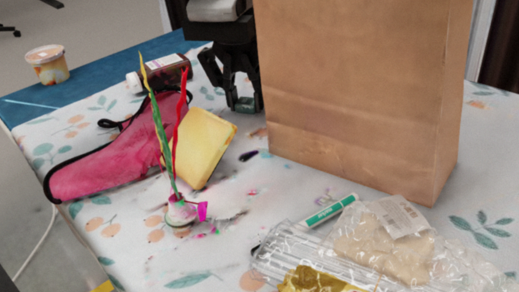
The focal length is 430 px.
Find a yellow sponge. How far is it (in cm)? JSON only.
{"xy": [199, 128], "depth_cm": 54.7}
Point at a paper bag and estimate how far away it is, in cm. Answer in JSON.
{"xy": [373, 101], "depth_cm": 44.8}
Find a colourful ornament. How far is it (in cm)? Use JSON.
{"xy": [178, 212], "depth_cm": 48.8}
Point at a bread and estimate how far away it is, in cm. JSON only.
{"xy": [390, 238], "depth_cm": 39.2}
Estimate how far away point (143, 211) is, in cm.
52.9
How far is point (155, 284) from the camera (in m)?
0.438
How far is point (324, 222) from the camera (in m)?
0.481
